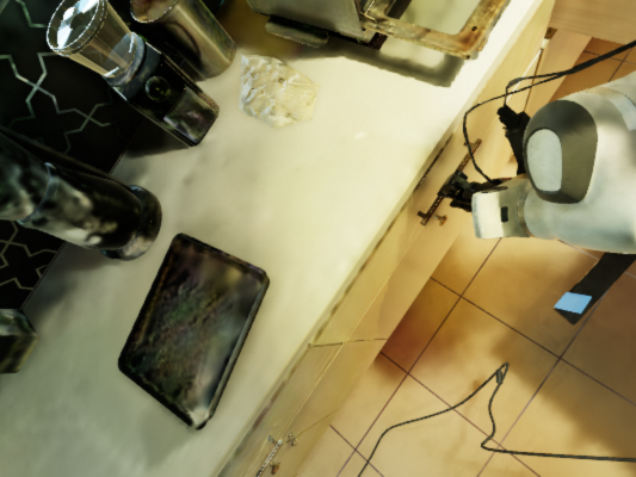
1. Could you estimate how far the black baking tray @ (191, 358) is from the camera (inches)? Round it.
Approximately 25 in.
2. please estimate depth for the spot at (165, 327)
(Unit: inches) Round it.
Approximately 27 in.
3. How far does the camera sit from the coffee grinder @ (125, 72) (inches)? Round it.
Approximately 25 in.
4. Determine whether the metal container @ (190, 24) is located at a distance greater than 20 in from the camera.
Yes.
